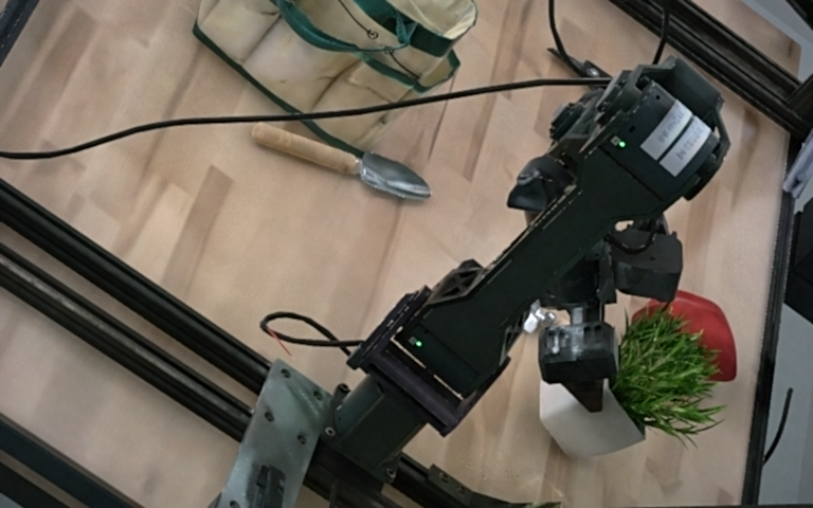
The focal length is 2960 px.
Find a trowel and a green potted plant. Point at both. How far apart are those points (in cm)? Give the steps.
Trowel: at (409, 182), depth ≈ 250.4 cm
Green potted plant: at (627, 404), depth ≈ 235.0 cm
Gap in the image plane ≈ 25.0 cm
Depth gap = 250.4 - 235.0 = 15.4 cm
Straight-line distance = sqrt(gap in the image plane^2 + depth gap^2) = sqrt(25.0^2 + 15.4^2) = 29.4 cm
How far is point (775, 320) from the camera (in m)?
2.735
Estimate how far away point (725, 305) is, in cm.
269.7
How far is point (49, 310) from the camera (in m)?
2.113
